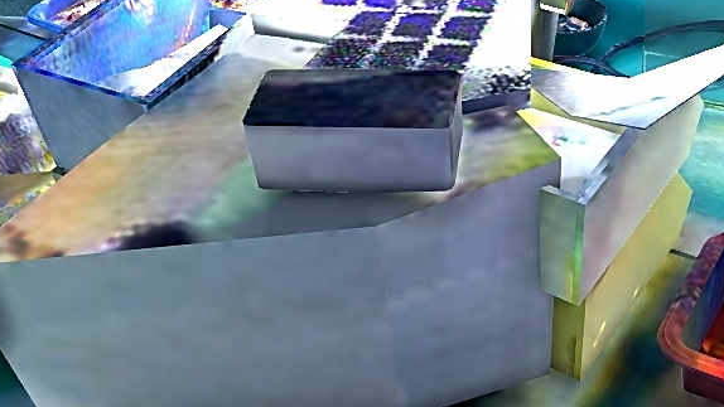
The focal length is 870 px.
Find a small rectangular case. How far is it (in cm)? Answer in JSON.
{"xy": [344, 151], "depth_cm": 39.2}
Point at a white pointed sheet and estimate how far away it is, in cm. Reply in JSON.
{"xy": [631, 100], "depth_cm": 41.4}
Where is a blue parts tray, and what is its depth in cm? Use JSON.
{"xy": [52, 6], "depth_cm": 87.2}
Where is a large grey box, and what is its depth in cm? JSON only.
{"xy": [130, 308], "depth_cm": 42.7}
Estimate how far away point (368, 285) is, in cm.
41.8
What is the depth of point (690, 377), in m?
0.470
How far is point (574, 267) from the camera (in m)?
0.424
